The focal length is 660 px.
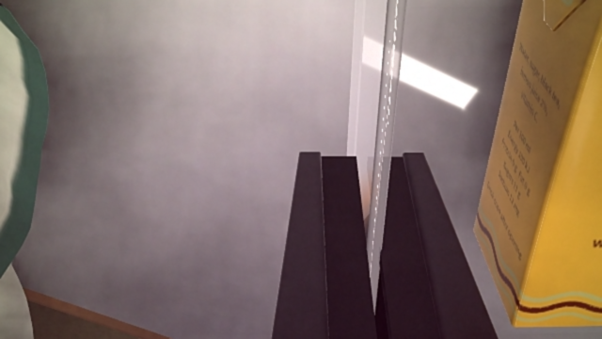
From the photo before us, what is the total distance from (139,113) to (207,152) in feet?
0.09

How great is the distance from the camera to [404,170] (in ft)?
0.45

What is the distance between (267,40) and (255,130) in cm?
3.3

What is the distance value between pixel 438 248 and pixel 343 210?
2.0 cm

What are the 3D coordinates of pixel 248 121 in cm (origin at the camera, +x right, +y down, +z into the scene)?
(-1.7, -1.6, 21.6)

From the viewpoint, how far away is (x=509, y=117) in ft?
0.57

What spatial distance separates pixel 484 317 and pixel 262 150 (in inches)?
5.11

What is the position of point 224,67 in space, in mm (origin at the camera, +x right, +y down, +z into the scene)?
(-24, -32, 204)

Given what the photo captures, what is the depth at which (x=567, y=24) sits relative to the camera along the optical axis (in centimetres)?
13.9

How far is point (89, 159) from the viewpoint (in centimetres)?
22.7

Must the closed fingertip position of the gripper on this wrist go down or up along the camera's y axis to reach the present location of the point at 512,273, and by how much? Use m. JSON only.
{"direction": "down", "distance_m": 0.021}

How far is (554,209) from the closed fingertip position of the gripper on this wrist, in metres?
0.05

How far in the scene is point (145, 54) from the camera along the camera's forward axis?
0.662ft

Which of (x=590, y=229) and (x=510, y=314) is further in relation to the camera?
(x=510, y=314)

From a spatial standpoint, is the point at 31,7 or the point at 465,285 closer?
the point at 465,285

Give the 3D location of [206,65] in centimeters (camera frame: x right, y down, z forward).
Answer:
(-2.9, -3.2, 20.4)

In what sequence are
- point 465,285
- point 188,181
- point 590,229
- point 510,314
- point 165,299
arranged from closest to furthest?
point 465,285, point 590,229, point 510,314, point 188,181, point 165,299

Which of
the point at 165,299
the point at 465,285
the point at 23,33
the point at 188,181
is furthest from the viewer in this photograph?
the point at 165,299

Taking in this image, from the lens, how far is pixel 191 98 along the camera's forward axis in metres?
0.21

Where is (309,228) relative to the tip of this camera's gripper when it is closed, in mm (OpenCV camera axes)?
(-11, 4, -24)

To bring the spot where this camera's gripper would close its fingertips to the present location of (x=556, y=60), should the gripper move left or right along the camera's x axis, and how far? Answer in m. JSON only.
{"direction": "right", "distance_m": 0.043}

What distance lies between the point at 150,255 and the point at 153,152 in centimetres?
5.0

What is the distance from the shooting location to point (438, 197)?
0.419ft

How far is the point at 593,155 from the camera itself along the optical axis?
14.6 centimetres

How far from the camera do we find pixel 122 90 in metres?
0.21

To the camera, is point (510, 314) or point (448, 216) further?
point (510, 314)
